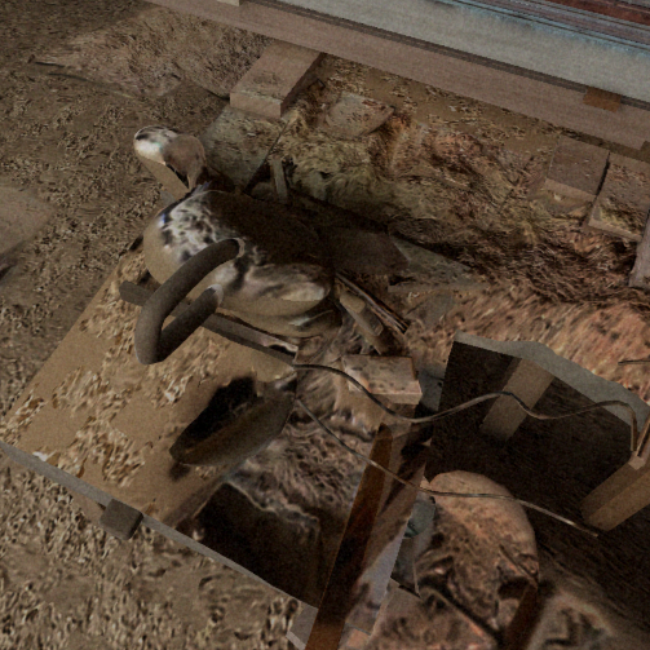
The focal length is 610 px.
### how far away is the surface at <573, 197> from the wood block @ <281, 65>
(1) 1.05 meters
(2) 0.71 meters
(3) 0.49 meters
(2)

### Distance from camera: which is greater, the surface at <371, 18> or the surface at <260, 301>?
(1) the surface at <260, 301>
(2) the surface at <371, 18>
(2)

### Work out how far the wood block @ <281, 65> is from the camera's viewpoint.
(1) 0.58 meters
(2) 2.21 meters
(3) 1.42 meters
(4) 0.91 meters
(3)

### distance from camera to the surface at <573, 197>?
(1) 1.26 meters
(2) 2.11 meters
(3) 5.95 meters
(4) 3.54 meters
(1)

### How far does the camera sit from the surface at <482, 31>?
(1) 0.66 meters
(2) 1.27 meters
(2)

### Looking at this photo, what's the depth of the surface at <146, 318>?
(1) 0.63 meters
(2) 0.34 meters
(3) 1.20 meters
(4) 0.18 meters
(1)

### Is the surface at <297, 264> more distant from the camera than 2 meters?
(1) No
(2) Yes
(1)

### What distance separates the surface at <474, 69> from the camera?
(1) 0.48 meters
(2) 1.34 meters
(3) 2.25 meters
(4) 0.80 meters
(2)

